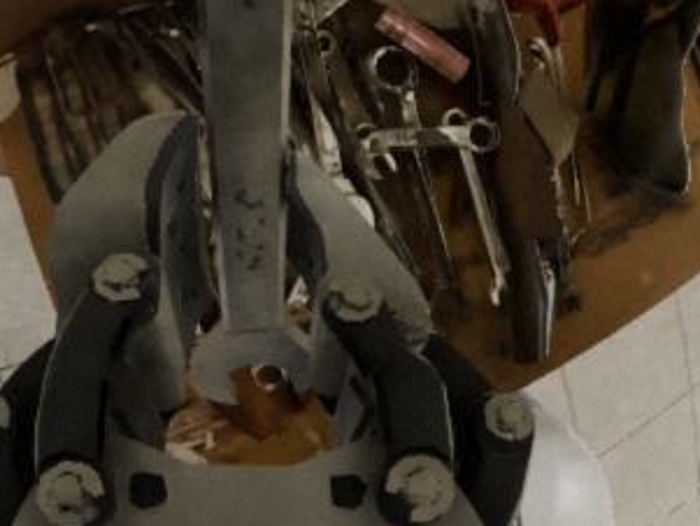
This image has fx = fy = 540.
Is the dark tools @ (x=36, y=77) or the surface at (x=231, y=420) the nearer one?
dark tools @ (x=36, y=77)
Looking at this photo, what's the depth of the surface at (x=219, y=178) (centimeters)?
11.9
I'd like the distance from the camera to the surface at (x=566, y=468). Measure in centimeters.
52.2
If you measured straight from the surface at (x=375, y=310) to the dark tools @ (x=36, y=77) with a ruler, what would you get (centimeters)?
30.4
